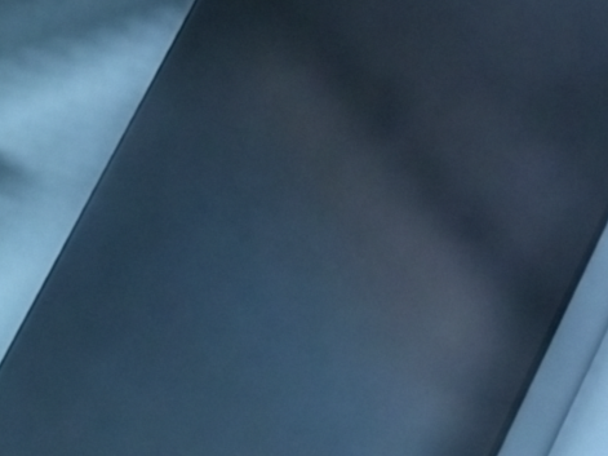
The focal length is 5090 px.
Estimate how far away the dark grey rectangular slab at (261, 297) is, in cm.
60.0
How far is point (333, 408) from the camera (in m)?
0.588
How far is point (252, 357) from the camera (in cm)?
59.2
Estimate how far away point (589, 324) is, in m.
0.608
